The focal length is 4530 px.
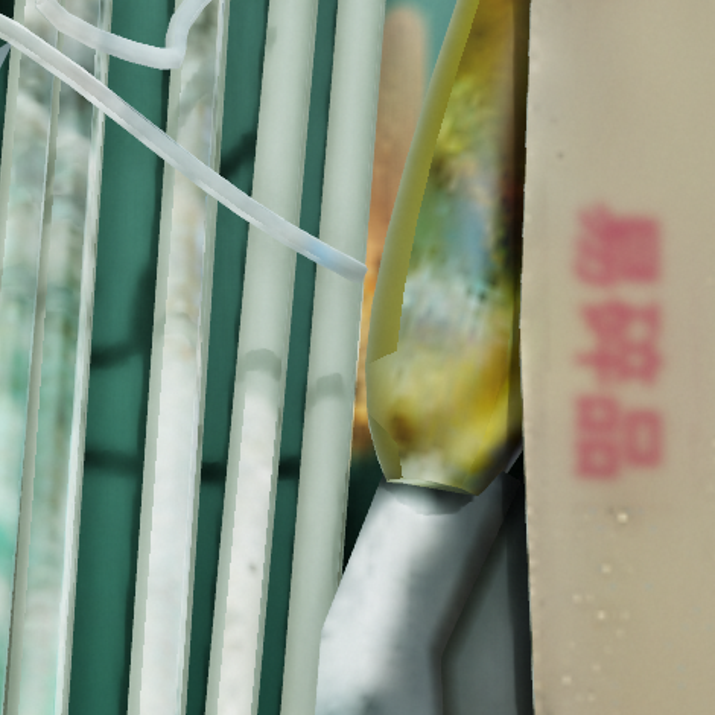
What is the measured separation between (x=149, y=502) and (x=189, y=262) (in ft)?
0.092

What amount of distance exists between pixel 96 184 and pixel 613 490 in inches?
3.15

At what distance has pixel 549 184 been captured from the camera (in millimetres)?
466

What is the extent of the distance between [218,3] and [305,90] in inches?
0.54

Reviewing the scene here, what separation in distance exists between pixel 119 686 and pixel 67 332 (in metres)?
0.038

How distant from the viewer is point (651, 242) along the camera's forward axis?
0.465 meters

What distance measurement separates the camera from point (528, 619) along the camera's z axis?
0.462m

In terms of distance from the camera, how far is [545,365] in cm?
46.1

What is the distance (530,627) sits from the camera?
0.462 meters

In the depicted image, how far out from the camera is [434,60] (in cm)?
51.5

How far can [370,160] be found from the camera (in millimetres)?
508

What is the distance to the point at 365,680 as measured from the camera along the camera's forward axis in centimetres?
46.1

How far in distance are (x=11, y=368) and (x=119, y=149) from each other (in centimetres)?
4.0

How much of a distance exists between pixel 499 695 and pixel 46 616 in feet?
0.163

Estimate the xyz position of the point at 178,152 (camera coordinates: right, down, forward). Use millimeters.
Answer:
(-19, -21, 477)

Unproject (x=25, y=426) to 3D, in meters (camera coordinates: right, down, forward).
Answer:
(-0.035, 0.007, 0.483)

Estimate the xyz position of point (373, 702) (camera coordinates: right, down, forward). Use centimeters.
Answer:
(0.2, 3.5, 46.0)

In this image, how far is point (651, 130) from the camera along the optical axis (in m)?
0.468
